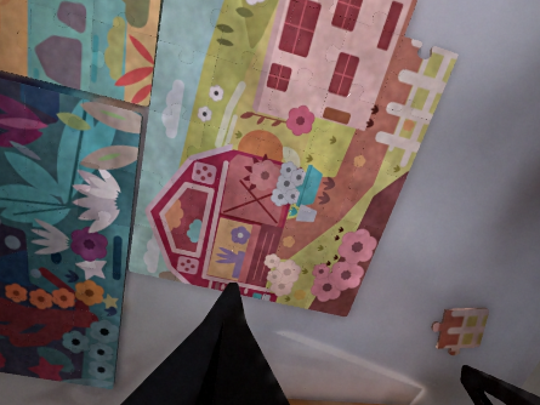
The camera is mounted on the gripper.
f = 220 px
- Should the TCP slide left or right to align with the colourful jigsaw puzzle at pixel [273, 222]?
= right
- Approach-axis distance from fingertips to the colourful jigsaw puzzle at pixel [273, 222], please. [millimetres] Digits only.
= 100
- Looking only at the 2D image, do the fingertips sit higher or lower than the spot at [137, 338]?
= higher
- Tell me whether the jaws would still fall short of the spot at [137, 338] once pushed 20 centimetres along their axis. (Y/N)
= N
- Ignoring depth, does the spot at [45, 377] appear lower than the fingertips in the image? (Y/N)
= Y
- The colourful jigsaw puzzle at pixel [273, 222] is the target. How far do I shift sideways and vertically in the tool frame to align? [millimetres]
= 29 right, 17 down
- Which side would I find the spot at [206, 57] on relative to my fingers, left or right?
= left
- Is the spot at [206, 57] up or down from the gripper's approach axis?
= up
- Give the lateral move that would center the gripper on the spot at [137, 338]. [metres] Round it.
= 0.12 left
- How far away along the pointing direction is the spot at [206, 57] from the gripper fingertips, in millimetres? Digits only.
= 126
